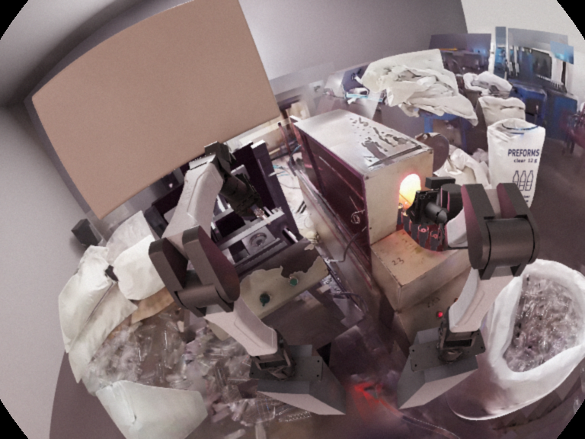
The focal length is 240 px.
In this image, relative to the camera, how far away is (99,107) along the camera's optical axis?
0.428 metres

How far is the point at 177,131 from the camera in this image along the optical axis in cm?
57.0

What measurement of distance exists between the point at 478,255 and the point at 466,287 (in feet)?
0.430

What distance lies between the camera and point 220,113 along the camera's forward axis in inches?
23.84

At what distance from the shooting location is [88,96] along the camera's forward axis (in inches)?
15.65

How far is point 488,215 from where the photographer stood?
22.2cm

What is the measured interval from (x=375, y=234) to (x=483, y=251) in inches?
23.71

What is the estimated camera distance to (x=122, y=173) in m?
0.537

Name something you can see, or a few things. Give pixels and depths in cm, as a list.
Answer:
- steel mould block (263, 235): 85.6 cm
- large tan box (111, 100): 43.8 cm

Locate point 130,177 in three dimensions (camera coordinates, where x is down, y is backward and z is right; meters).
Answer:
(-0.118, -0.555, -0.458)

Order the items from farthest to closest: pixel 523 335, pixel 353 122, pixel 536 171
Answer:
pixel 536 171 → pixel 353 122 → pixel 523 335

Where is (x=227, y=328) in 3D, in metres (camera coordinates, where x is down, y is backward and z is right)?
(0.185, -0.364, -0.111)

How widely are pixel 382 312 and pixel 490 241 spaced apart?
86.8 centimetres

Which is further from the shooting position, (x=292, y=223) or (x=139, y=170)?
(x=292, y=223)

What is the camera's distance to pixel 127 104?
18.38 inches

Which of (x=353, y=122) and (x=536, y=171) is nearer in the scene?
(x=353, y=122)

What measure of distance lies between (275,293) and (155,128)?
60.5 centimetres

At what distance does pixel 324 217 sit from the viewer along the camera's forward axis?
1469 millimetres
